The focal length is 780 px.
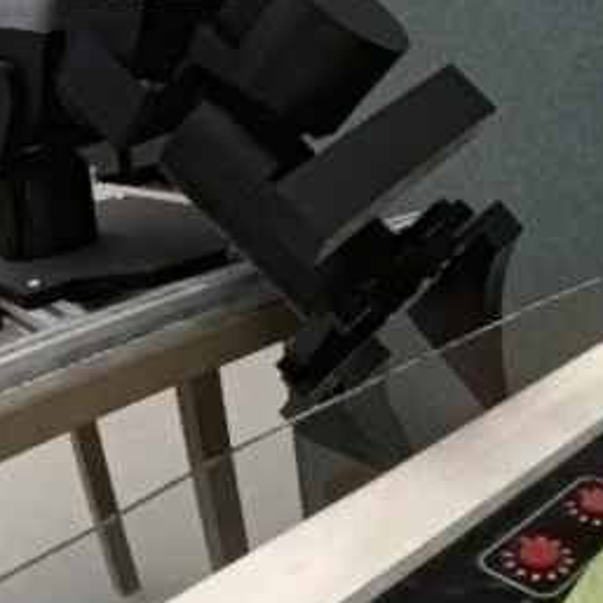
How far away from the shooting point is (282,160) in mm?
334

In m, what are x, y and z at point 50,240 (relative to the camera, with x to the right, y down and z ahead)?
(-0.139, -0.037, 0.420)

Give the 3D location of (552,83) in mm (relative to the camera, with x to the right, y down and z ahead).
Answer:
(163, -153, 498)

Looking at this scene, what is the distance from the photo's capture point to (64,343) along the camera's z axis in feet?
1.067

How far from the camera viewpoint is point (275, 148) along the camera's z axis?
336mm

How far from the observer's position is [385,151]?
26.3 centimetres

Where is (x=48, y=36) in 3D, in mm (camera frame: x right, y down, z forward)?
(-126, -132, 359)

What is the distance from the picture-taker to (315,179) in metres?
0.254

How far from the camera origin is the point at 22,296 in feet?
1.194

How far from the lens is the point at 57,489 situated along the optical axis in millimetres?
1311

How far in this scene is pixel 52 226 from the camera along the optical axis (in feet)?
1.373

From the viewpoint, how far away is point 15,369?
31.2 centimetres
